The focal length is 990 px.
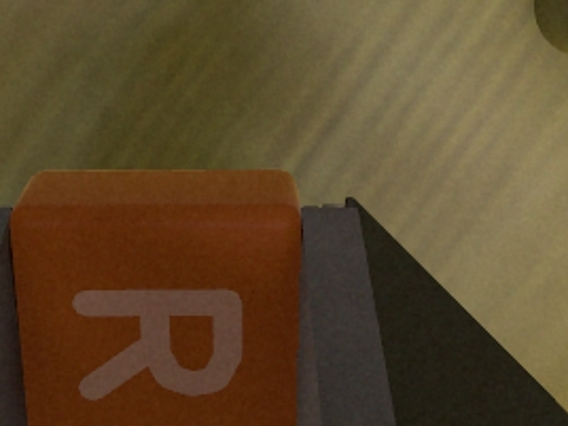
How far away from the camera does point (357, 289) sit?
9.4 cm

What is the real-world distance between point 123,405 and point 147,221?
0.022 metres

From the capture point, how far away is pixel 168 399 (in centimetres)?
10.9

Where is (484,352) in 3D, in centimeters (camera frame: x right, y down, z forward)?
(1.8, 1.2, 8.8)

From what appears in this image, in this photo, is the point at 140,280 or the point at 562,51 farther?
the point at 562,51

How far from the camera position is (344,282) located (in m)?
0.094

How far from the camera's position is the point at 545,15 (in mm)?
247

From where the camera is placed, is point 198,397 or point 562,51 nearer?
point 198,397

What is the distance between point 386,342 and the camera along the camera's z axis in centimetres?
8.9

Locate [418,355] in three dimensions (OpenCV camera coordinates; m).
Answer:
(0.012, 0.013, 0.088)

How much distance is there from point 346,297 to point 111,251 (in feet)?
0.085

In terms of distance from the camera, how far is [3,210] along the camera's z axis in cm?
10.2

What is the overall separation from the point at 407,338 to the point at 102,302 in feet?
0.111

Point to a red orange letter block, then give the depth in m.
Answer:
(198, 314), 0.105 m

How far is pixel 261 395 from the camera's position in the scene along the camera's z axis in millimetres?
110

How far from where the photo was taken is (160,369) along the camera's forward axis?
0.353 feet

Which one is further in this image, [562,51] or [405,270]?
[562,51]
